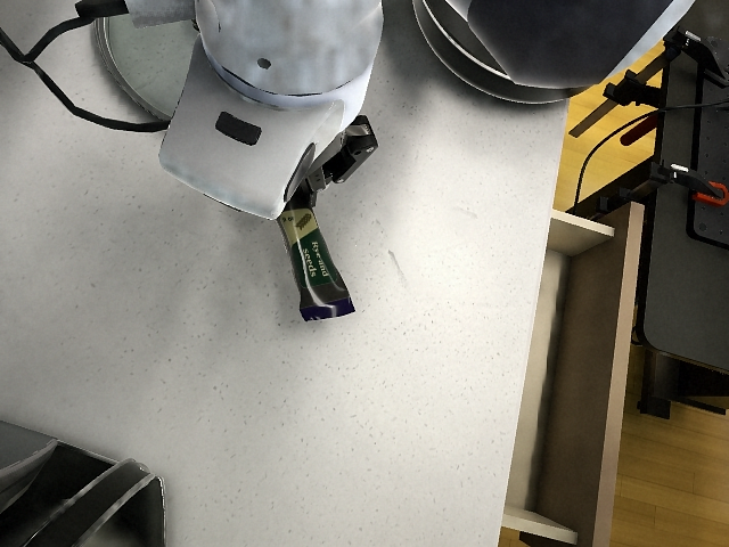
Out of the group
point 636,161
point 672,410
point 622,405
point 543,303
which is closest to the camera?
point 622,405

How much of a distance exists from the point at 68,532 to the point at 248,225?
294mm

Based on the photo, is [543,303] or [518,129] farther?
[543,303]

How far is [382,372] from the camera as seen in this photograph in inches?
18.49

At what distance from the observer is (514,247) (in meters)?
0.523

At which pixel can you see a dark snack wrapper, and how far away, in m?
[327, 282], 0.426 m

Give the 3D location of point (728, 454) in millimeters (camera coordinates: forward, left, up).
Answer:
(1428, -1059, -525)

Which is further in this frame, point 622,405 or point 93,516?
point 622,405

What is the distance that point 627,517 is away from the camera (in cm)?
133.8

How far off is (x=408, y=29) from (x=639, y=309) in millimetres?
430

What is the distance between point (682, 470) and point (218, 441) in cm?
147.1

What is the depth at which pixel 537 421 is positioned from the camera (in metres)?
0.650

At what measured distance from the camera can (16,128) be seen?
18.54 inches

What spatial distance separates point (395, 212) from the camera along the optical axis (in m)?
0.511

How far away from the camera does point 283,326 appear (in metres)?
0.465

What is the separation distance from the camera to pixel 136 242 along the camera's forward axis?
1.519 ft

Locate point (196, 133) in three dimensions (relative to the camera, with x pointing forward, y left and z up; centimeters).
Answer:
(23.3, 8.0, 6.6)

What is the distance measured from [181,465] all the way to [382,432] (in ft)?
0.585
